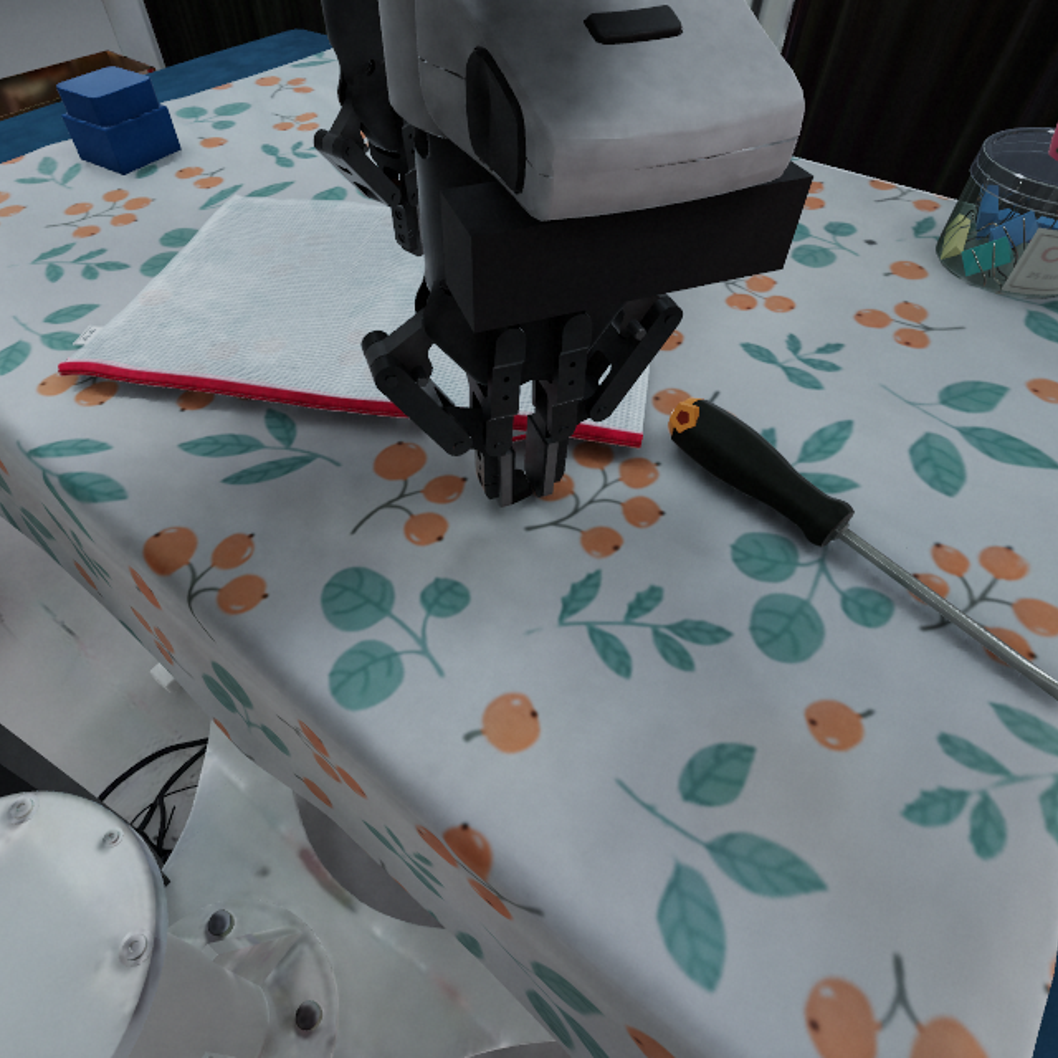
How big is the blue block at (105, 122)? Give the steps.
Real span ≈ 8.4 cm
Edges: (71, 138), (157, 100)
Span in pixels = √((157 − 71)² + (138 − 100)²) = 94 px
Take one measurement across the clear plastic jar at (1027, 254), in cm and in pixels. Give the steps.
Real span ≈ 5.3 cm
Edges: (1017, 297), (1038, 212)
Span in pixels = √((1038 − 1017)² + (297 − 212)²) = 88 px
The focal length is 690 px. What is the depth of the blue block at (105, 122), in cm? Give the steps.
Distance = focal length × real span / span in pixels = 690 × 8.4 / 94 = 61.7 cm
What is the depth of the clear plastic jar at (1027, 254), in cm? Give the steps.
Distance = focal length × real span / span in pixels = 690 × 5.3 / 88 = 41.6 cm
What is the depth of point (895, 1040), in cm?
20.6
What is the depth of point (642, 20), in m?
0.151
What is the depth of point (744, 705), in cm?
27.5
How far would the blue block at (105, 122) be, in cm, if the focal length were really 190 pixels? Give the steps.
Distance = focal length × real span / span in pixels = 190 × 8.4 / 94 = 17.0 cm
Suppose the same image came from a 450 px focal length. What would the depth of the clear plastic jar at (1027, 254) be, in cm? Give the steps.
Distance = focal length × real span / span in pixels = 450 × 5.3 / 88 = 27.1 cm
